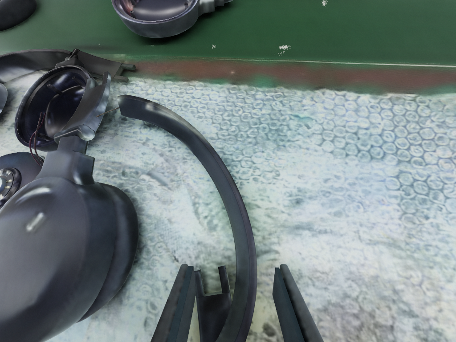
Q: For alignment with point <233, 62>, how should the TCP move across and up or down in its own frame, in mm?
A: 3 mm to the right; 151 mm up
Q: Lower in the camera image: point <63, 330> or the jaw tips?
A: point <63, 330>
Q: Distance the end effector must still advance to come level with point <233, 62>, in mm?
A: around 151 mm
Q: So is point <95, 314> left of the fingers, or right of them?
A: left
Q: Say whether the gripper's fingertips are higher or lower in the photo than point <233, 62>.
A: lower
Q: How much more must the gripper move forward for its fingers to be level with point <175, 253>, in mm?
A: around 39 mm
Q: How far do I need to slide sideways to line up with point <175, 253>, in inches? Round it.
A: 2 in to the left
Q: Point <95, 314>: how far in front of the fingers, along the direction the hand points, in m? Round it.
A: around 0.02 m
